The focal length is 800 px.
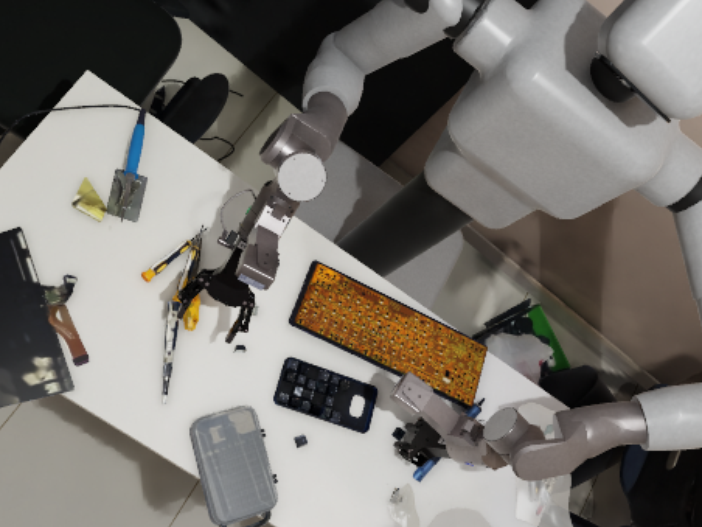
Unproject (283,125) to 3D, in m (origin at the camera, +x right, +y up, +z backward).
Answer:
(-0.091, 0.186, -1.082)

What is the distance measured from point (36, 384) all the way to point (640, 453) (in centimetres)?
141.0

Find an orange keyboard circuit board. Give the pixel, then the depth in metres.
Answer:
(460, 361), 1.415 metres

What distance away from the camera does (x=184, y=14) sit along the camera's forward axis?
7.333ft

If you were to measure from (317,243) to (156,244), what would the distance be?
0.276m

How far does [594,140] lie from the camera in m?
1.044

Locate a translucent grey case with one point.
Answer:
(243, 454)

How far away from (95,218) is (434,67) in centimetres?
94.0

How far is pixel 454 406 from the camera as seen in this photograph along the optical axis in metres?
1.407

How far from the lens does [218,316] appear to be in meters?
1.295

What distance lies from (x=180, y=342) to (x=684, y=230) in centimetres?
76.8

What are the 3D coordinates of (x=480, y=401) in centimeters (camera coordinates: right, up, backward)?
(22.8, -24.3, -141.4)

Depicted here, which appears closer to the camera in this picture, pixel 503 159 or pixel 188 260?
pixel 503 159

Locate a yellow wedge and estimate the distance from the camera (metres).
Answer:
[90, 207], 1.257 metres

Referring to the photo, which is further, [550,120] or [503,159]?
[503,159]

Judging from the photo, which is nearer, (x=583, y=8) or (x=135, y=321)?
(x=583, y=8)

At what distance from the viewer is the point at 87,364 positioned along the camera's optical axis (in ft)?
3.940

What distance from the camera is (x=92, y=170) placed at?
1284 millimetres

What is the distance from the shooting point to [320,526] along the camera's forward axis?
4.146 feet

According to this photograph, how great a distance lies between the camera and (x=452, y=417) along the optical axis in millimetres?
1178
